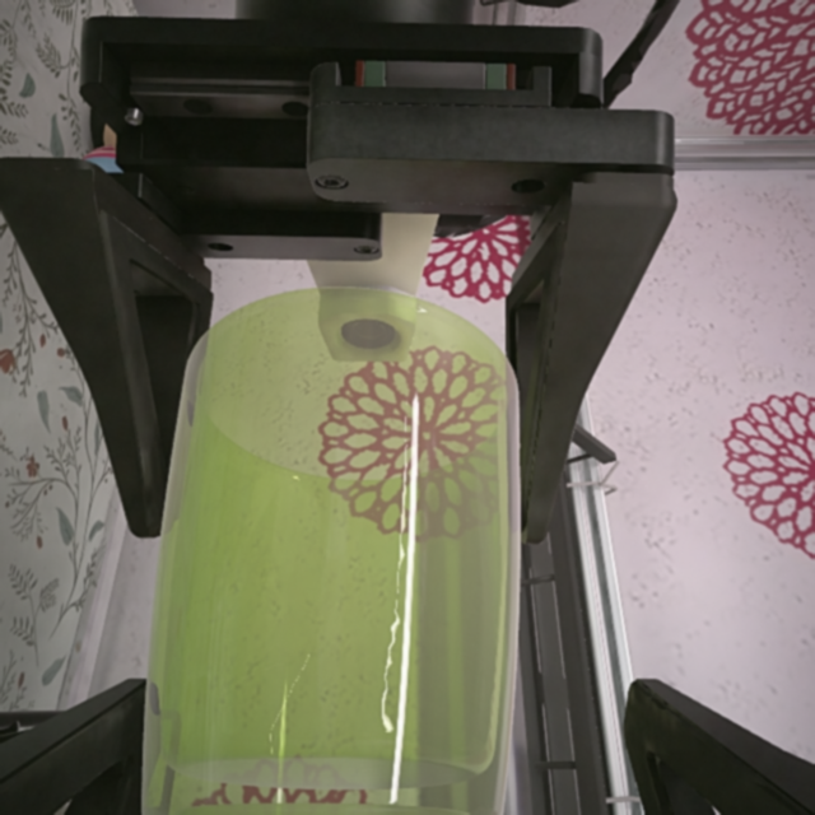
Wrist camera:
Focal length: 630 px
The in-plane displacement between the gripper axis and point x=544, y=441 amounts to 3.2 centimeters right and 4.8 centimeters up.
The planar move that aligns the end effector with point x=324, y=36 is 1.3 centimeters left and 12.6 centimeters up.
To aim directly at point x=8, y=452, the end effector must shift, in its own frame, down.
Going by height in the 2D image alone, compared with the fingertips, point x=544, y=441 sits higher.
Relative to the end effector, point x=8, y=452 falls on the left.
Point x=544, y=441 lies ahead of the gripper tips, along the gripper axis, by 2.5 centimeters.
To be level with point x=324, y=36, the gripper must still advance 3.0 centimeters.
